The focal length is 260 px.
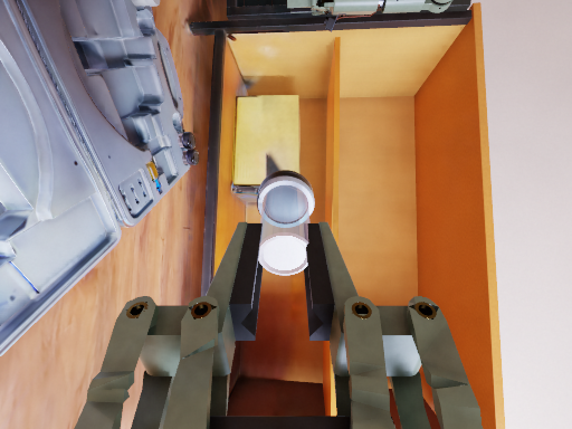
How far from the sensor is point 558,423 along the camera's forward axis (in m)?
1.09

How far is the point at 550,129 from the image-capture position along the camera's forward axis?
1228 millimetres

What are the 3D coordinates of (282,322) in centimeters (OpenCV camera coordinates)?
(-1.5, 42.5, 100.8)

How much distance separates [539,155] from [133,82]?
166.4 cm

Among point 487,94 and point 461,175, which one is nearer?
point 461,175

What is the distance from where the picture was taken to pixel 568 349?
1.12m

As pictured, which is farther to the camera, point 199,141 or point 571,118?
point 571,118

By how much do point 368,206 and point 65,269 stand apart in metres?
0.93

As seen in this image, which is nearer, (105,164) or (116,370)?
(116,370)

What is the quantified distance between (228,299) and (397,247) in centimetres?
101.8

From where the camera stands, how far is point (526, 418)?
3.632 ft

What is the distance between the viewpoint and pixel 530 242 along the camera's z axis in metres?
1.18

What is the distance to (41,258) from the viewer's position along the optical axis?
285 millimetres

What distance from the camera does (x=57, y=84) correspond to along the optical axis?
27.9 centimetres

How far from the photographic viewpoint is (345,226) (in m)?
1.02

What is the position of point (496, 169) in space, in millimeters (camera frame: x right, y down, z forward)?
(1013, -218, 1230)

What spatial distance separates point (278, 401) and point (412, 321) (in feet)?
3.23
